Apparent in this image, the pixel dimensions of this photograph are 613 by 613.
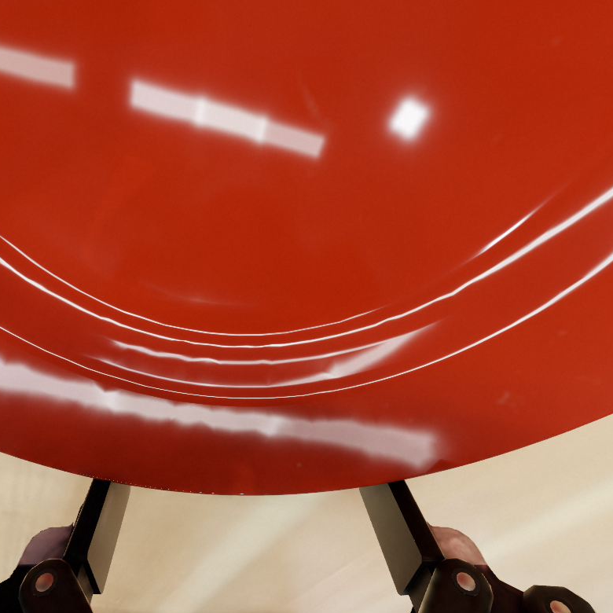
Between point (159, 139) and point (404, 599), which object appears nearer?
point (159, 139)

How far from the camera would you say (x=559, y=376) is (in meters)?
0.107

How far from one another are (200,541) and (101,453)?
0.353 feet

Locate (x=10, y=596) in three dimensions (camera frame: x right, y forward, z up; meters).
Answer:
(-0.070, 0.065, -0.069)

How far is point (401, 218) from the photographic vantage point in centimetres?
9.5

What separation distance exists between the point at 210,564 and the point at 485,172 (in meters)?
0.213

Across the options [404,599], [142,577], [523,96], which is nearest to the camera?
[523,96]

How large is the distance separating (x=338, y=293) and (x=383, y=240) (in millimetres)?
17

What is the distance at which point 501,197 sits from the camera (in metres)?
0.099

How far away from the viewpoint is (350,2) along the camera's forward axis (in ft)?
0.235

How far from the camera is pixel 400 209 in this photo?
3.70 inches

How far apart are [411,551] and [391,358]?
5.3 cm

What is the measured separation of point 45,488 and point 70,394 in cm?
8.2

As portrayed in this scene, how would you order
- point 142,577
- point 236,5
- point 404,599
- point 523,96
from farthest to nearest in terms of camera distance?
point 404,599 > point 142,577 > point 523,96 > point 236,5

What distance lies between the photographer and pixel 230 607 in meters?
0.216

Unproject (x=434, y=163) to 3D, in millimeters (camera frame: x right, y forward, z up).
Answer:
(24, 90, 28)

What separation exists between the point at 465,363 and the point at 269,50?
0.084 meters

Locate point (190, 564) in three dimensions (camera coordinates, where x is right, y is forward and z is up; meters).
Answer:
(-0.066, 0.178, -0.146)

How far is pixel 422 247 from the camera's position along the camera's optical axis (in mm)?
101

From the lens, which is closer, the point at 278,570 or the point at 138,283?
the point at 138,283

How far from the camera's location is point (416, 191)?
9.3cm

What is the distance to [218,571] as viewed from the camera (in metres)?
0.186

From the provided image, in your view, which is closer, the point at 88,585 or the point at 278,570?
the point at 88,585
